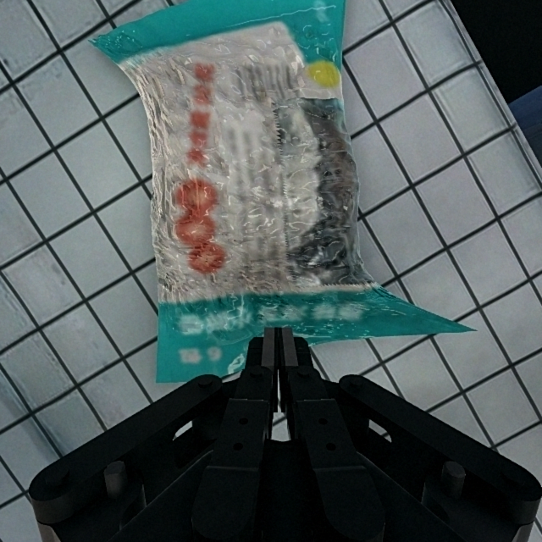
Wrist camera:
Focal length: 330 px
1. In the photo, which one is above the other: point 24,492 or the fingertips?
The fingertips.
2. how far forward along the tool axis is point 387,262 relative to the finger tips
Approx. 7.1 centimetres.
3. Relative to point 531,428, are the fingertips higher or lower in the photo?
Higher.
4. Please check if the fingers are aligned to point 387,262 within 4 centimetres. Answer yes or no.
No.
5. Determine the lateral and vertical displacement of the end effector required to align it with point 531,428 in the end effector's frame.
18.1 centimetres to the right and 9.1 centimetres down.
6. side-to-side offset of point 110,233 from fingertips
11.0 centimetres to the left.
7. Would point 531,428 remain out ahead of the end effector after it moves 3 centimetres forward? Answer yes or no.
Yes.
